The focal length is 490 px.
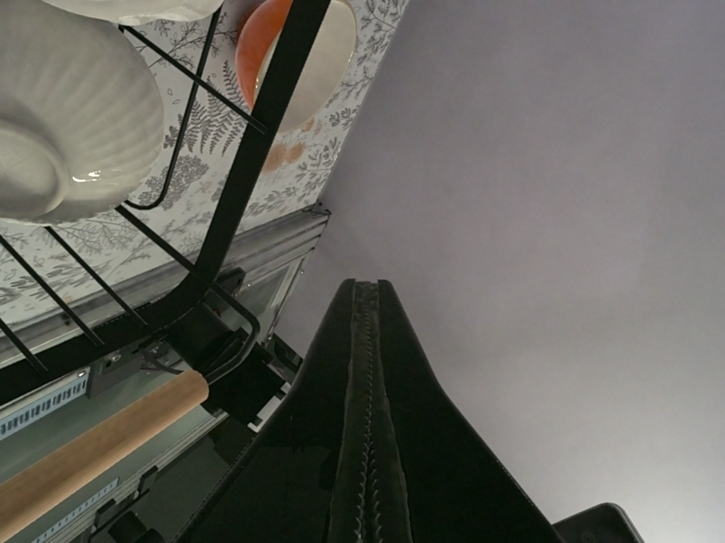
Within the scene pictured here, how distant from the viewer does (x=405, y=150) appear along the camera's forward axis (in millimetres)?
704

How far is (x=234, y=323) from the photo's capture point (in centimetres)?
79.3

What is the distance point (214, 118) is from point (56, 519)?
2.246 ft

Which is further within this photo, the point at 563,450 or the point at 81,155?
the point at 563,450

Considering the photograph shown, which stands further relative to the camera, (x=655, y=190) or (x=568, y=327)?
(x=568, y=327)

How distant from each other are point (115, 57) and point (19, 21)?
0.036 meters

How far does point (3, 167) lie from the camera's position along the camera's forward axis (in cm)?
20.1

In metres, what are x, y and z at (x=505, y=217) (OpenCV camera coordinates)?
(0.194, -0.074, 0.666)

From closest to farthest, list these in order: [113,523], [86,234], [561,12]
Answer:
[86,234], [561,12], [113,523]

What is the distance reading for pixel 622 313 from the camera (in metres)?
0.634

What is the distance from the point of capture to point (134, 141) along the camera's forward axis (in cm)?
23.1

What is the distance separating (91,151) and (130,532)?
3.256 ft

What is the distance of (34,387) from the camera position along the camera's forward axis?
20.8 centimetres

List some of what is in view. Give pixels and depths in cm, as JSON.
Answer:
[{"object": "black wire dish rack", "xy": [40, 493], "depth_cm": 18.6}]

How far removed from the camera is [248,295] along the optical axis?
76.2 centimetres

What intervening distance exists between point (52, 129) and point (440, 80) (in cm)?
53.4

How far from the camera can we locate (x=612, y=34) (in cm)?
53.2

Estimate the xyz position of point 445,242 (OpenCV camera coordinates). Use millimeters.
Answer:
(123, -42, 725)
